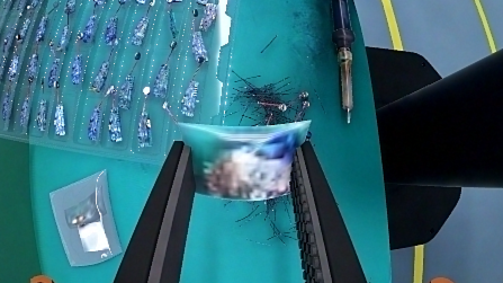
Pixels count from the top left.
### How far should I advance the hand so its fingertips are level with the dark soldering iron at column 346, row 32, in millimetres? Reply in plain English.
Counting only the direction the gripper points, the dark soldering iron at column 346, row 32 is ahead of the jaw tips by 138 millimetres.

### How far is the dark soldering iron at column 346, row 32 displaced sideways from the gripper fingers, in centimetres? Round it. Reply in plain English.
Relative to the jaws, the side-to-side position of the dark soldering iron at column 346, row 32 is 8 centimetres to the right.

